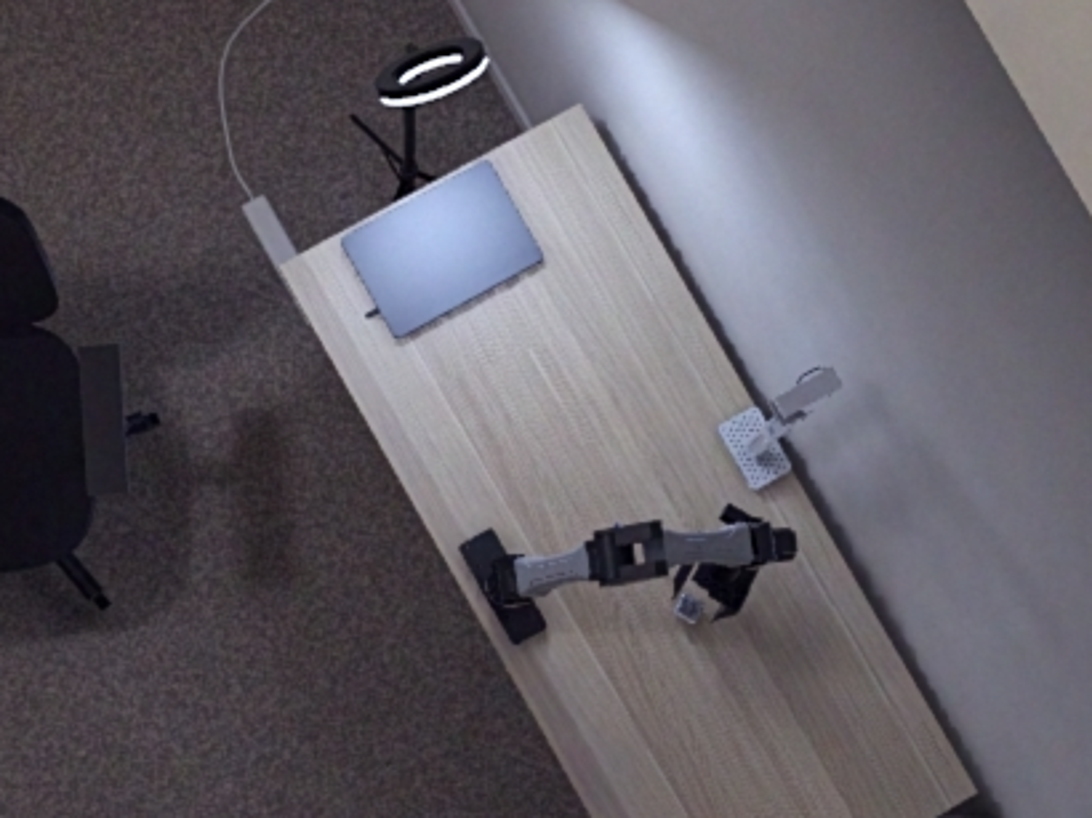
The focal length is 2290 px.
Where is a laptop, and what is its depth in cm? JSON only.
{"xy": [424, 249], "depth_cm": 400.3}
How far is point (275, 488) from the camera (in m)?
4.689
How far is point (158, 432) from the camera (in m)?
4.682
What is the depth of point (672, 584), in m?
3.995
